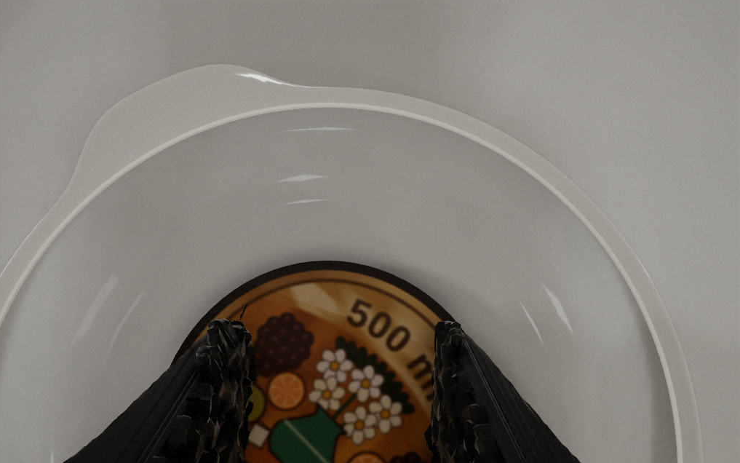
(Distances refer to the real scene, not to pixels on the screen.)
The spot at pixel <165, 440> lies at a distance from the spot at pixel <317, 413> of about 2.6in.
Looking through the camera, the spot at pixel <317, 413> is about 5.1in away.
The range from the camera to the spot at pixel <325, 414> is 5.1in.
